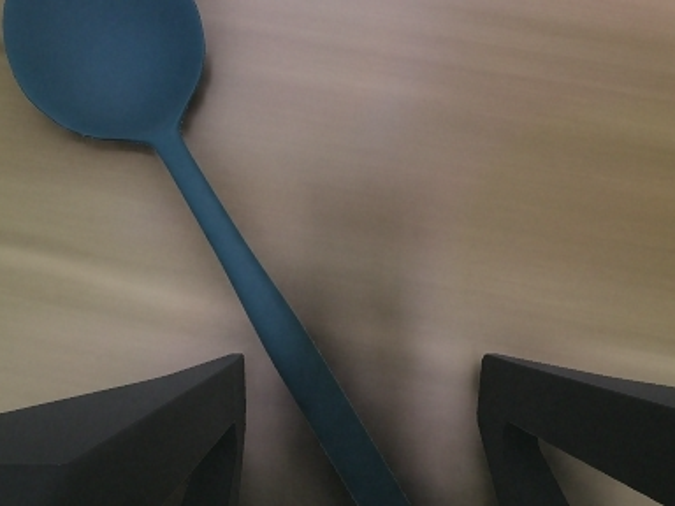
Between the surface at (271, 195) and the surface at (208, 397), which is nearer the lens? surface at (208, 397)
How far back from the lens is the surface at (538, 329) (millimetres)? 124
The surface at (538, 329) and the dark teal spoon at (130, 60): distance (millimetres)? 105
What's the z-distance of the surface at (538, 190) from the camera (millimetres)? 133
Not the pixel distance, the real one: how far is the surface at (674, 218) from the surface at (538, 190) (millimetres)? 29
